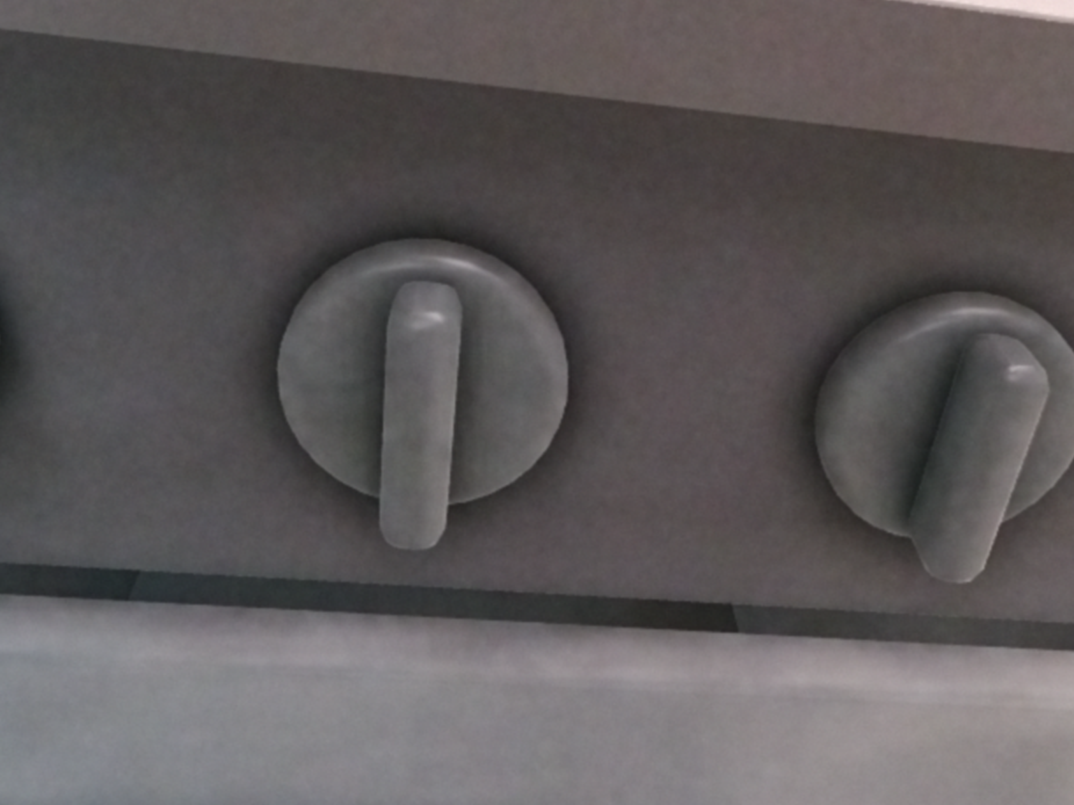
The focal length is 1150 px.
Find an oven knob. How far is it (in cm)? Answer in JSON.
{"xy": [930, 391], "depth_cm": 15.0}
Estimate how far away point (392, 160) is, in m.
0.138
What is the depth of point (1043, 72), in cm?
12.9
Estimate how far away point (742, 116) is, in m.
0.139
